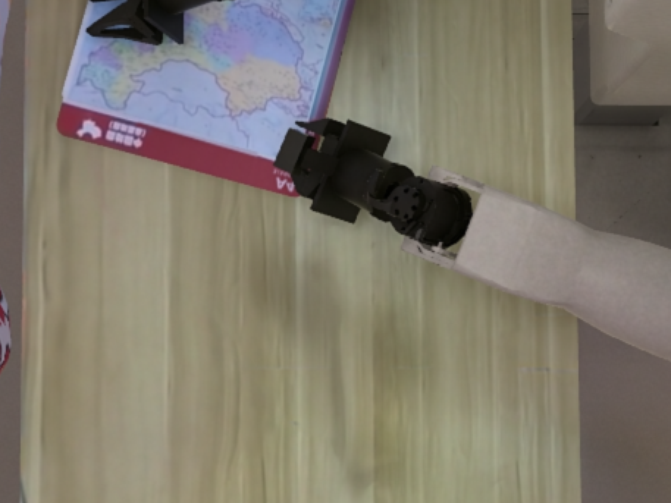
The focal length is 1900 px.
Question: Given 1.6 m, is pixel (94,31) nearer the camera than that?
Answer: No

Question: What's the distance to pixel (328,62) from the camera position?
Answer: ~2.08 m

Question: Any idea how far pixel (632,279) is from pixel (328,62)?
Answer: ~0.44 m

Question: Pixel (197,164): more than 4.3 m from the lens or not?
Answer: No

